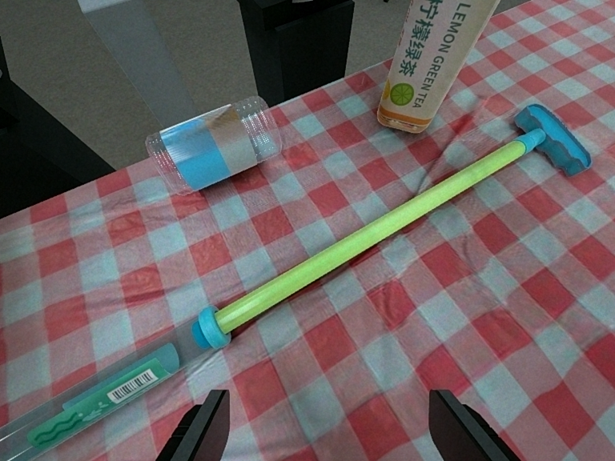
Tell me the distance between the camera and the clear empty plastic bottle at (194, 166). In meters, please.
0.213 m

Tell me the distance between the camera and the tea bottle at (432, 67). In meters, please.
0.214 m

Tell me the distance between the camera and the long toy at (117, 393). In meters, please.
0.162 m

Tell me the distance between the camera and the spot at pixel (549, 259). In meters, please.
0.226 m

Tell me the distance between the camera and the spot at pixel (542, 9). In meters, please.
0.379 m

